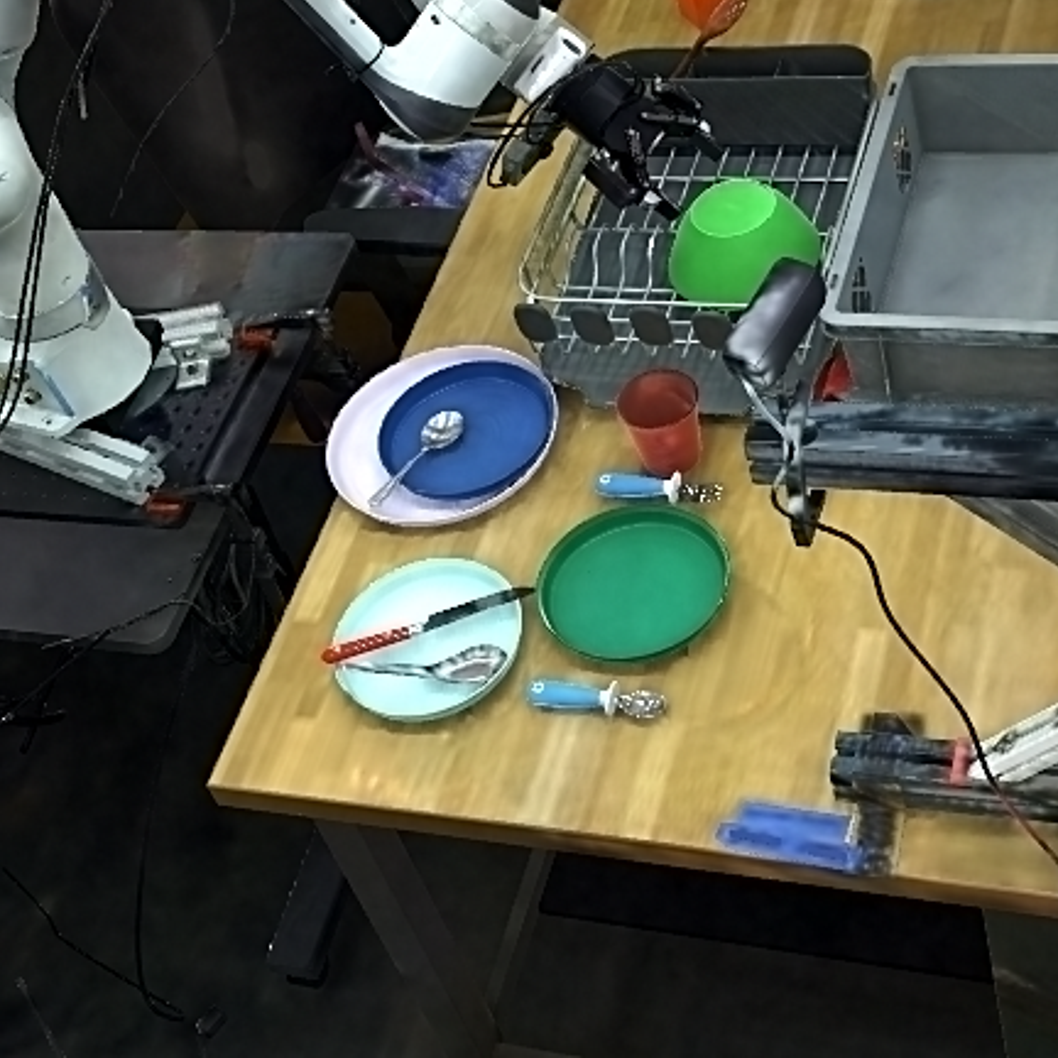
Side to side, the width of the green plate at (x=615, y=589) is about 0.18 m.
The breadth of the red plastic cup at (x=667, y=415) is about 0.07 m.
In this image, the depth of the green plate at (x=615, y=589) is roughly 1.96 m.
